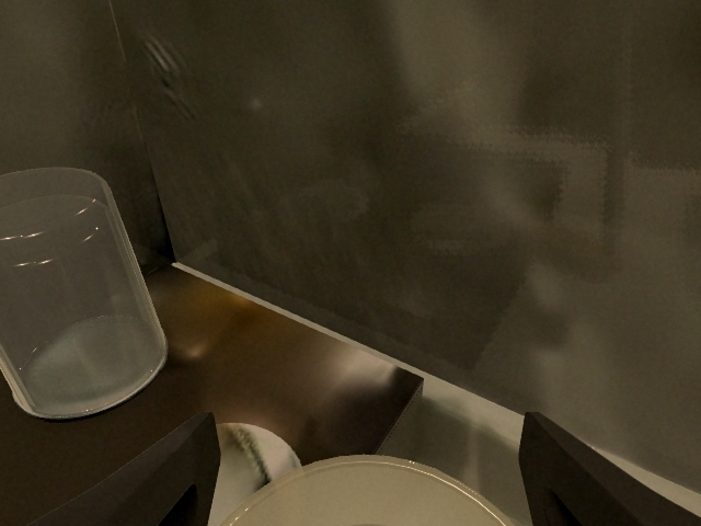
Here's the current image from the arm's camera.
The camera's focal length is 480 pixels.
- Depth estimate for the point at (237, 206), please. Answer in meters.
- ~0.274 meters
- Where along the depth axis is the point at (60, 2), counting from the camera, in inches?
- ~9.0 inches
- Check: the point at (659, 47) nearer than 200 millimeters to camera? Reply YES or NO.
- YES
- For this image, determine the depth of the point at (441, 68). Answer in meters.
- ~0.171 meters
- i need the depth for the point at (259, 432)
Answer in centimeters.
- ~20.1 centimeters
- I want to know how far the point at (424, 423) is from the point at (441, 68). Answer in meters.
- ~0.174 meters
